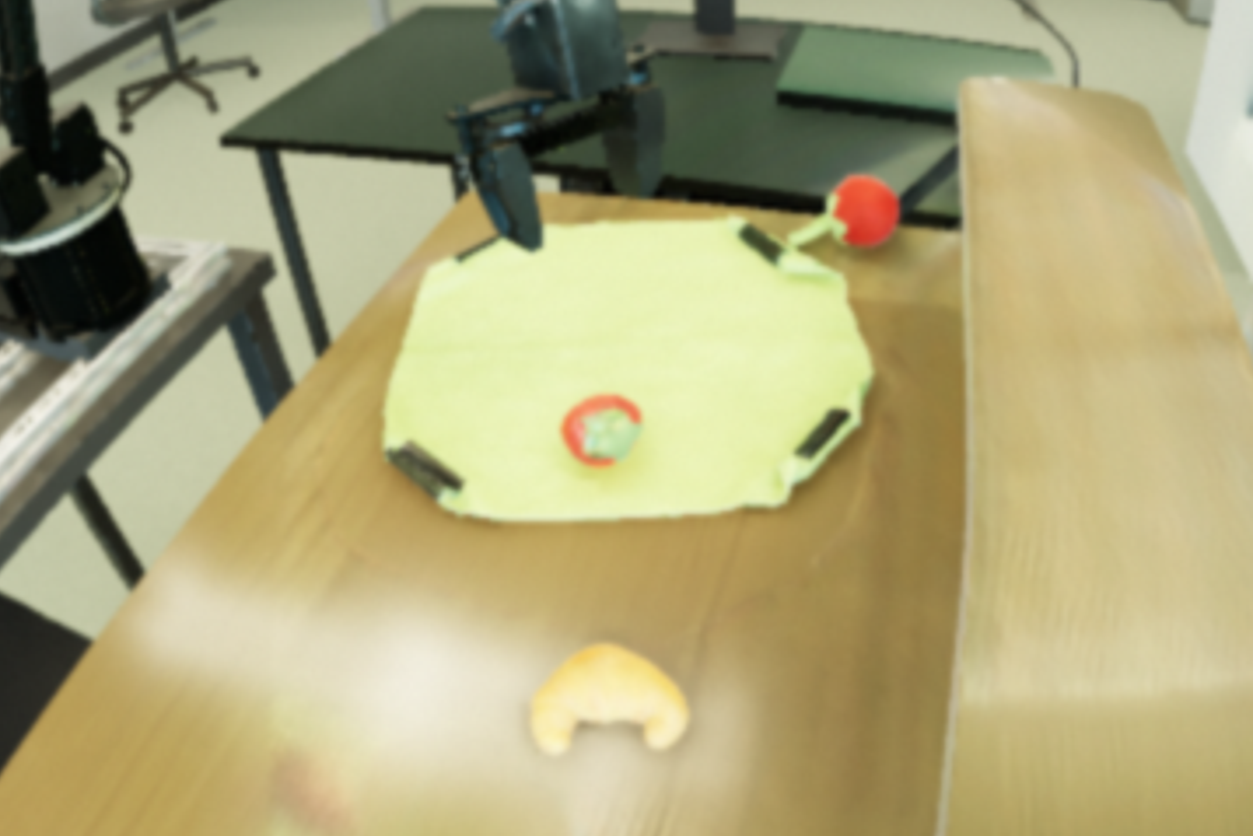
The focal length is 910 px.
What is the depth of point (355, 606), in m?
0.410
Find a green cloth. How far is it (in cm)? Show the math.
Position in the image: (722, 337)
Edge pixels: (392, 376), (870, 362)
Size in the image = √((870 − 392)² + (376 − 362)²) = 478 px
True size ≈ 29.5 cm
Depth = focal length × true size / size in the image = 910 × 29.5 / 478 = 56.2 cm
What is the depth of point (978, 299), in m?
0.368
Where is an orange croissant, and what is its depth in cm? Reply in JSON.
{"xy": [572, 683], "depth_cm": 34.9}
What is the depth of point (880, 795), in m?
0.319
